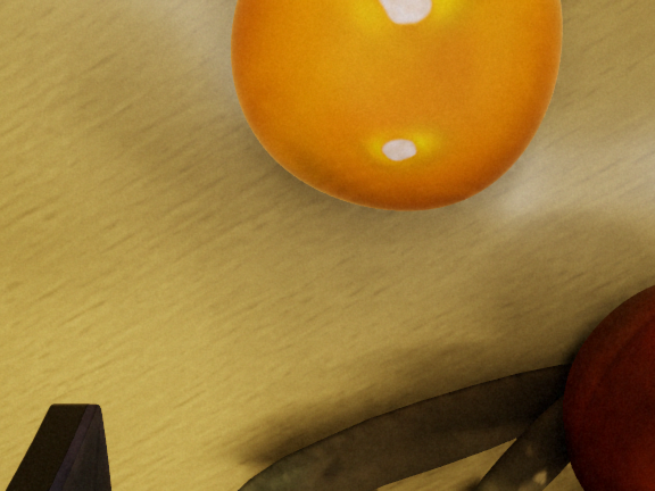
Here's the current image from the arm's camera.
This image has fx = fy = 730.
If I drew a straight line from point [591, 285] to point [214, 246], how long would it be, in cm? Best guess: 12.0 centimetres.
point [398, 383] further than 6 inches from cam Yes
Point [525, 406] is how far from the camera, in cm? Roughly 24.0 centimetres from the viewpoint.
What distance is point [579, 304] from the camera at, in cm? Maybe 24.0 centimetres.
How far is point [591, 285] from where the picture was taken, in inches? Around 9.3 inches.
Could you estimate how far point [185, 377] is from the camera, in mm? It's about 241 millimetres away.
